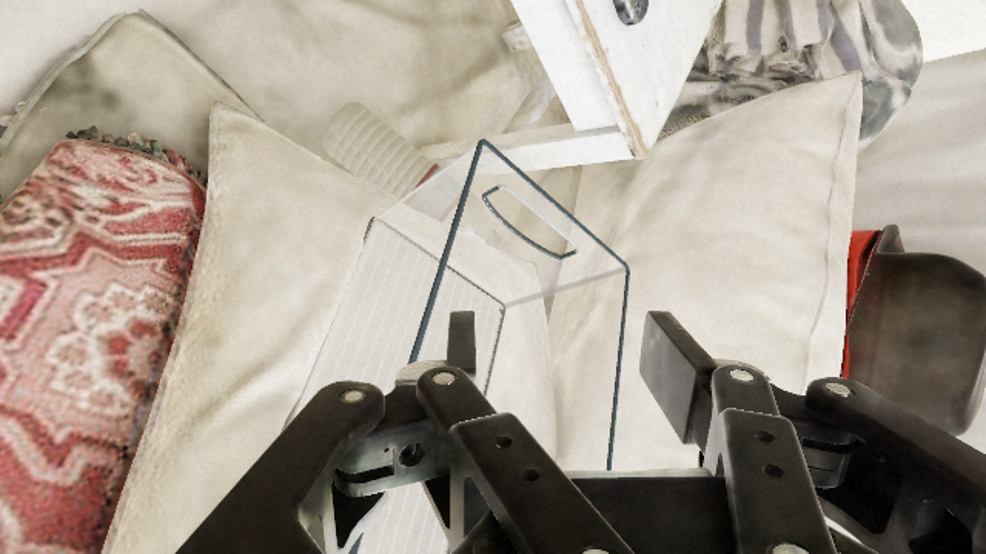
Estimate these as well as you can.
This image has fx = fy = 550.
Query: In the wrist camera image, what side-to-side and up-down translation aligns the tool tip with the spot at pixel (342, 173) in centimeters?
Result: Left by 11.9 cm / up by 0.5 cm
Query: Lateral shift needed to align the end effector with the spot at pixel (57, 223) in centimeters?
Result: Left by 25.4 cm
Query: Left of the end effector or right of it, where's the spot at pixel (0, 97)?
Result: Left
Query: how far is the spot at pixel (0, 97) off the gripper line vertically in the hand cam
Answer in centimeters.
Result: Up by 6.3 cm
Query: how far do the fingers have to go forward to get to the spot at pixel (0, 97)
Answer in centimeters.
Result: 22.9 cm
